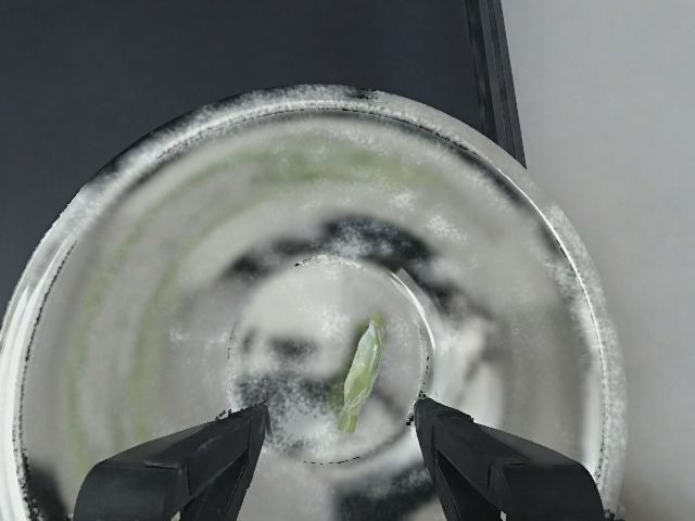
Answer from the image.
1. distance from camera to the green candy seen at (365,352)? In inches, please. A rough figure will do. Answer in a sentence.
It's 8 inches away.
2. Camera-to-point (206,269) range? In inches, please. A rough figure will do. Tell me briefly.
About 8 inches.
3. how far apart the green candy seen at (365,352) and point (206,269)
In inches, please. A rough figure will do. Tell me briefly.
Best guess: 4 inches.
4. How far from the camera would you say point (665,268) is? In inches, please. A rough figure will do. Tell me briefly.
Approximately 7 inches.
